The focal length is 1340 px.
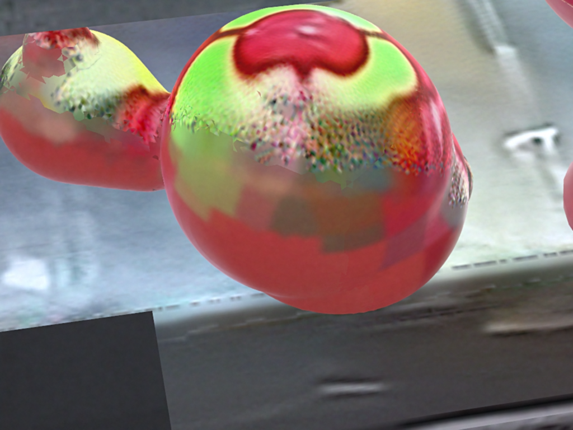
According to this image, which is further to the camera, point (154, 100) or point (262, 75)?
point (154, 100)

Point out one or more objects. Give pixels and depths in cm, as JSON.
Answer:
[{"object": "red turtle toy", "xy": [284, 103], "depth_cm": 32.5}]

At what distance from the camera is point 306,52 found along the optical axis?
0.329 meters

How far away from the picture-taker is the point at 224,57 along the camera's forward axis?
13.28 inches

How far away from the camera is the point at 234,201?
33.0 centimetres

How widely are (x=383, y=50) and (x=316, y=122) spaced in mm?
31

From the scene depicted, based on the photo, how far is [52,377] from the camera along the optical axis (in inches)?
6.03

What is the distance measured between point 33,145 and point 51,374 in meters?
0.211

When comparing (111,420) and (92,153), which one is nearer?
(111,420)

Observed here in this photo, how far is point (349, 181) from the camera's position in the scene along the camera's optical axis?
325mm

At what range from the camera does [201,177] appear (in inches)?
13.14

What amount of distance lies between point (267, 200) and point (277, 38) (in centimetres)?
4.1

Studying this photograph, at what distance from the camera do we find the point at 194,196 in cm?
33.8

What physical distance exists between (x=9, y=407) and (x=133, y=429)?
1.4cm

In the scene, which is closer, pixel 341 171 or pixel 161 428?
pixel 161 428

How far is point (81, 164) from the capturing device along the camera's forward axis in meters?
0.360

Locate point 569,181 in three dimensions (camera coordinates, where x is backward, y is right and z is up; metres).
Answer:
(-0.390, 0.083, 0.010)

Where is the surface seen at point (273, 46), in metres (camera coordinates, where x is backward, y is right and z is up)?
(-0.332, -0.003, 0.042)
